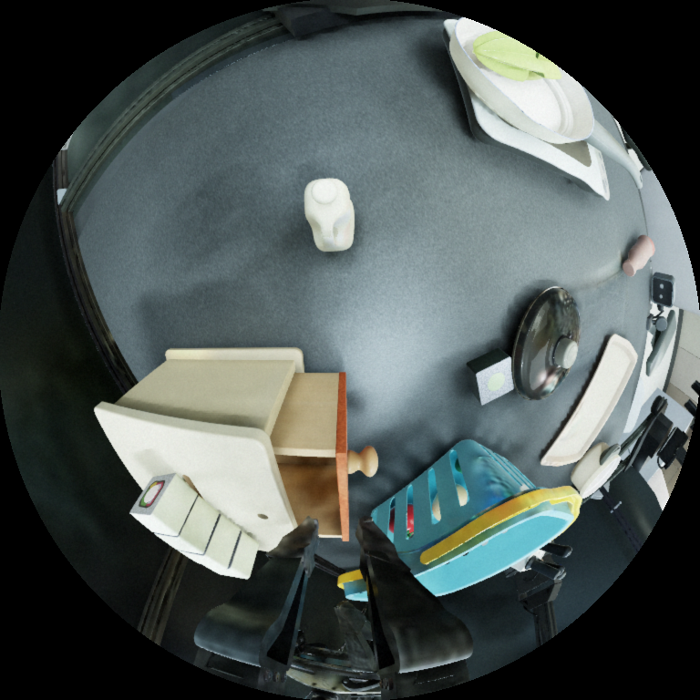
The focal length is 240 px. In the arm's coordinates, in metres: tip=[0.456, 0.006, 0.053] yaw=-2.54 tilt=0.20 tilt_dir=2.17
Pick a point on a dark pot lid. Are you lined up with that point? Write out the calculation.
Dark pot lid: pixel (549, 334)
Spot straight below the gripper: (339, 481)
Error right in the image ≈ 0.177 m
Error up in the image ≈ 0.065 m
Image right, in the arm's axes = (cos(yaw), sin(yaw)) = (cos(-2.54), sin(-2.54)) = (-0.824, -0.566)
Image up, in the arm's axes = (-sin(yaw), cos(yaw)) = (0.566, -0.824)
Move = error right × image right + error up × image up = 0.177 × (-0.824, -0.566) + 0.065 × (0.566, -0.824) = (-0.109, -0.154) m
Target = tip + move = (0.456, 0.006) + (-0.109, -0.154) = (0.347, -0.148) m
Length of the move = √((-0.109)² + (-0.154)²) = 0.189 m
Lined up (within 0.02 m)? 0.189 ≥ 0.02, so no
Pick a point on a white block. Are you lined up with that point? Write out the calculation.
White block: pixel (240, 553)
Spot straight below the gripper: (339, 481)
Error right in the image ≈ -0.072 m
Error up in the image ≈ -0.062 m
Image right, in the arm's axes = (cos(yaw), sin(yaw)) = (cos(-2.54), sin(-2.54)) = (-0.824, -0.566)
Image up, in the arm's axes = (-sin(yaw), cos(yaw)) = (0.566, -0.824)
Move = error right × image right + error up × image up = -0.072 × (-0.824, -0.566) + (-0.062) × (0.566, -0.824) = (0.024, 0.092) m
Target = tip + move = (0.456, 0.006) + (0.024, 0.092) = (0.480, 0.098) m
Length of the move = √(0.024² + 0.092²) = 0.095 m
Lined up (within 0.02 m)? 0.095 ≥ 0.02, so no
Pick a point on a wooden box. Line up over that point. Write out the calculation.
Wooden box: pixel (263, 415)
Spot straight below the gripper: (339, 481)
Error right in the image ≈ -0.041 m
Error up in the image ≈ 0.033 m
Image right, in the arm's axes = (cos(yaw), sin(yaw)) = (cos(-2.54), sin(-2.54)) = (-0.824, -0.566)
Image up, in the arm's axes = (-sin(yaw), cos(yaw)) = (0.566, -0.824)
Move = error right × image right + error up × image up = -0.041 × (-0.824, -0.566) + 0.033 × (0.566, -0.824) = (0.052, -0.004) m
Target = tip + move = (0.456, 0.006) + (0.052, -0.004) = (0.508, 0.002) m
Length of the move = √(0.052² + (-0.004)²) = 0.052 m
Lined up before moving (within 0.02 m)? 0.052 ≥ 0.02, so no
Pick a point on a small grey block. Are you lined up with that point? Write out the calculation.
Small grey block: pixel (493, 372)
Spot straight below the gripper: (339, 481)
Error right in the image ≈ 0.127 m
Error up in the image ≈ 0.028 m
Image right, in the arm's axes = (cos(yaw), sin(yaw)) = (cos(-2.54), sin(-2.54)) = (-0.824, -0.566)
Image up, in the arm's axes = (-sin(yaw), cos(yaw)) = (0.566, -0.824)
Move = error right × image right + error up × image up = 0.127 × (-0.824, -0.566) + 0.028 × (0.566, -0.824) = (-0.089, -0.095) m
Target = tip + move = (0.456, 0.006) + (-0.089, -0.095) = (0.367, -0.089) m
Length of the move = √((-0.089)² + (-0.095)²) = 0.130 m
Lined up (within 0.02 m)? 0.130 ≥ 0.02, so no
